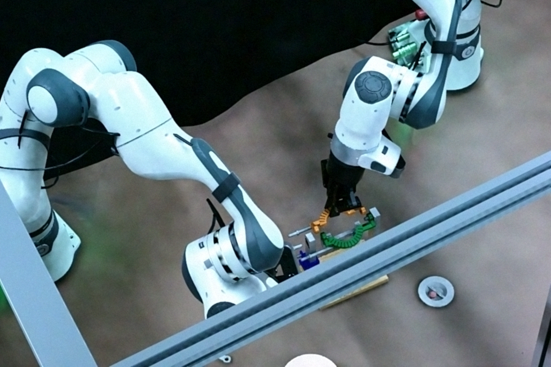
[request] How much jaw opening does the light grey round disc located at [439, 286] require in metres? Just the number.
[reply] 0.07
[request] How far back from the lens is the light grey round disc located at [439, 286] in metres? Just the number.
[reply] 2.62
